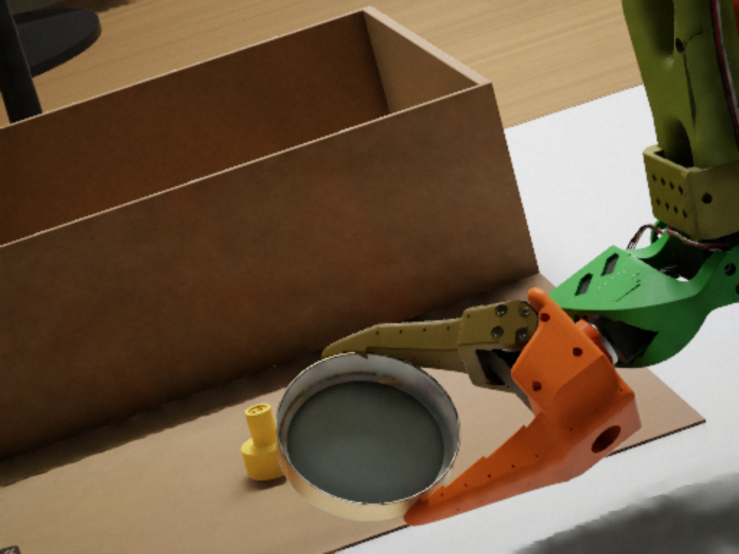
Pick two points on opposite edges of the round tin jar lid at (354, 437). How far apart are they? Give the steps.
Actual size ≈ 7.4 cm
Opposite edges: (276, 437), (460, 437)
Size in the image = 460 − 276 = 184 px
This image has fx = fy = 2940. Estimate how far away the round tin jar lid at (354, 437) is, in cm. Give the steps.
Distance from the camera = focal length × actual size ÷ size in the image = 2940 × 7.4 ÷ 184 = 118.2 cm
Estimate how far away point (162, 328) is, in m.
1.431
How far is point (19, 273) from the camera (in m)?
1.404
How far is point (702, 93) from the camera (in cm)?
114.5
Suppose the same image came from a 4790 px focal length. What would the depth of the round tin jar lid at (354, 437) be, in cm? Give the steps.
Distance from the camera = focal length × actual size ÷ size in the image = 4790 × 7.4 ÷ 184 = 192.6 cm
